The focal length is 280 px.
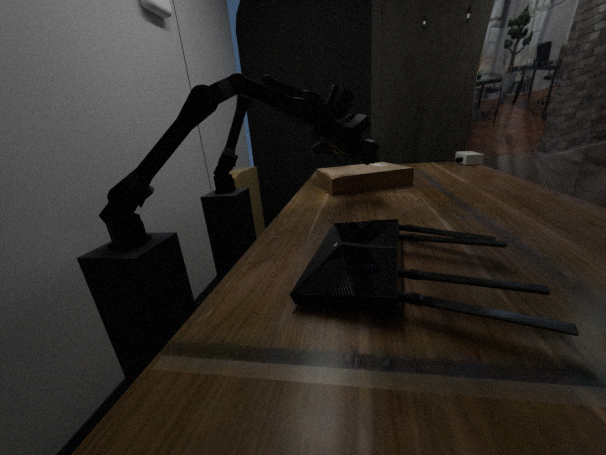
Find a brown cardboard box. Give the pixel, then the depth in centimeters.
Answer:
[385, 178], 89.3 centimeters

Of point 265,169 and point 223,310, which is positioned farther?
point 265,169

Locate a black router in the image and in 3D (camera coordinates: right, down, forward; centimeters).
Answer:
(355, 270), at (7.0, 5.7, 36.4)

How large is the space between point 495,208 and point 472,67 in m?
2.093

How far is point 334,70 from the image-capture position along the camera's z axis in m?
2.281

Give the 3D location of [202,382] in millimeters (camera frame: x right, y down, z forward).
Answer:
(-94, 146, 259)

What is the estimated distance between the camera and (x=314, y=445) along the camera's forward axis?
0.200 m

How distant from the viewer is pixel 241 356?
28.6 cm

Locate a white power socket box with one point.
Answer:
(474, 157)

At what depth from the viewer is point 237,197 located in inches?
40.38

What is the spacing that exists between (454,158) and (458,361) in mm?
2525

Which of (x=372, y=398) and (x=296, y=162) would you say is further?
(x=296, y=162)

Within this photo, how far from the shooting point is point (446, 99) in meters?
2.235

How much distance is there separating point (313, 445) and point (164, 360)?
17.6cm

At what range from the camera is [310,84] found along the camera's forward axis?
2.348 metres

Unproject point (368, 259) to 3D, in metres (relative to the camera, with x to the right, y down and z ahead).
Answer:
(0.092, 0.045, 0.388)

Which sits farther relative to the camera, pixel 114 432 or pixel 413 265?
pixel 413 265

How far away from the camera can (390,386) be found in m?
0.240

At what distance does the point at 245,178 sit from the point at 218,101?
1.712 m

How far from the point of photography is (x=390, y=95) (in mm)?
2293
